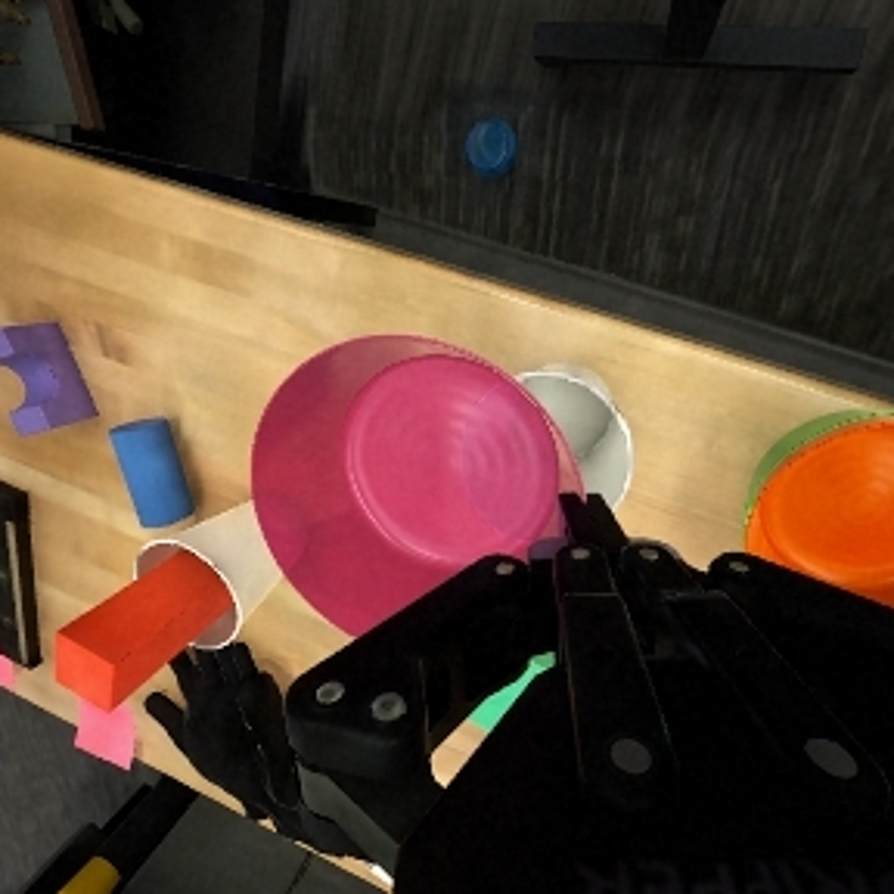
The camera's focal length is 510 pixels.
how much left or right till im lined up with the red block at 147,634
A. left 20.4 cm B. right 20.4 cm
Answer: A
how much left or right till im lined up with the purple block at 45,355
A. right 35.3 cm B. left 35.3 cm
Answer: B
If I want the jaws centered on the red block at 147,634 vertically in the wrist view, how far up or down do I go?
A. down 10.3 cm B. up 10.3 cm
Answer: A
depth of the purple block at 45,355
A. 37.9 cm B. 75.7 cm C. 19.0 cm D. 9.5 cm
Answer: A
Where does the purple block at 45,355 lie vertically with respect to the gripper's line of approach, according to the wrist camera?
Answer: up 1.8 cm
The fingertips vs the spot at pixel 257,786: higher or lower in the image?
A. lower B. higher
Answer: B
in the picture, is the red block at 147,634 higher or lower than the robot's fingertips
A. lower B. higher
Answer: A
